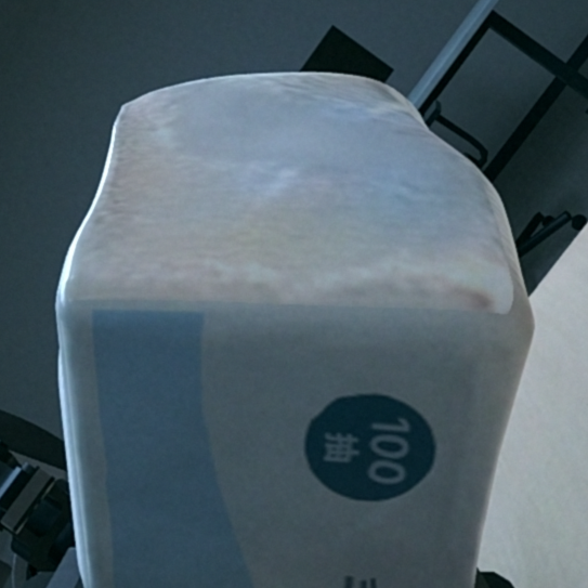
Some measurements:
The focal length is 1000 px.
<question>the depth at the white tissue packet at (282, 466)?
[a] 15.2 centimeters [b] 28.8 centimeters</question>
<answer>[a] 15.2 centimeters</answer>
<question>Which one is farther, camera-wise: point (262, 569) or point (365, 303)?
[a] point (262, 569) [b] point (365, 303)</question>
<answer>[a] point (262, 569)</answer>
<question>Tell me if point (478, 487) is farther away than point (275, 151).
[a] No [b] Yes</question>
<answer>[a] No</answer>
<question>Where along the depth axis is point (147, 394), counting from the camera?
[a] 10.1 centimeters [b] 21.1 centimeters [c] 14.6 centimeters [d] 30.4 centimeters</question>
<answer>[c] 14.6 centimeters</answer>
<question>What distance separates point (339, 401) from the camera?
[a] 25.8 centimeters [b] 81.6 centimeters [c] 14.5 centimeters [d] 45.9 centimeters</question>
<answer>[c] 14.5 centimeters</answer>
